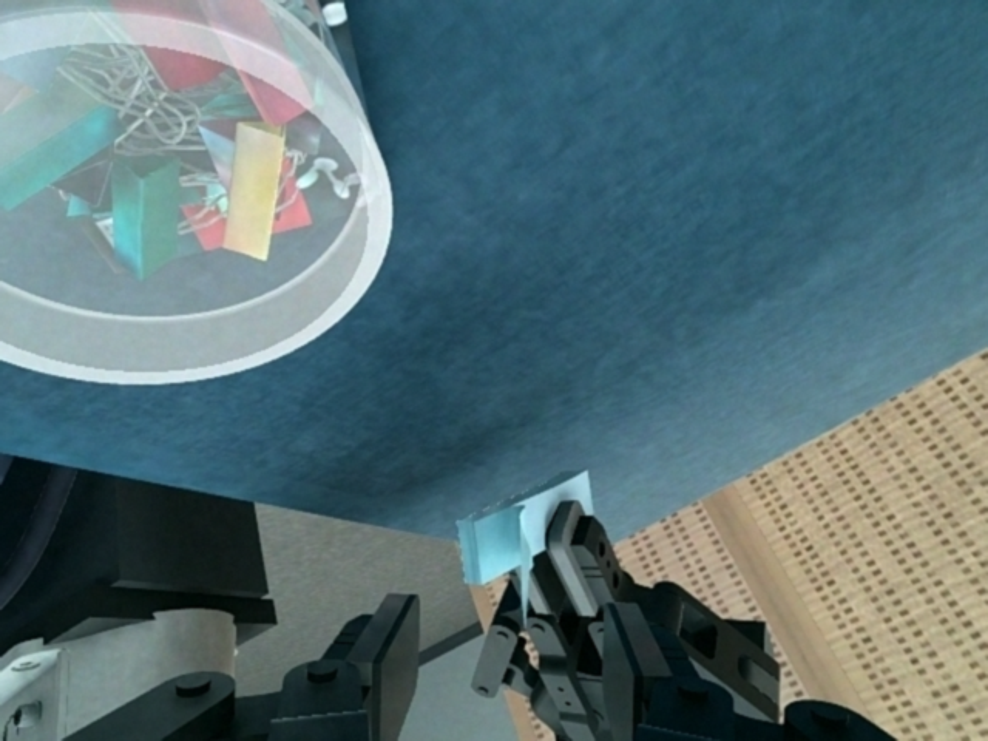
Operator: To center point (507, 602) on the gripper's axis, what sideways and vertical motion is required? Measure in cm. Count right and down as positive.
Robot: [-0.4, 3.3]
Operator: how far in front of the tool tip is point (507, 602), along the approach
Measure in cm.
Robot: 11.8
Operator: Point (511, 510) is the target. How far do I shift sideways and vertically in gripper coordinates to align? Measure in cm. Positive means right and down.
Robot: [-0.1, -1.6]
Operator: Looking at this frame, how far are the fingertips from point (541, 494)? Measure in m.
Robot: 0.083
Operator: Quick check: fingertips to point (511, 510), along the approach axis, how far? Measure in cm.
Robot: 6.5
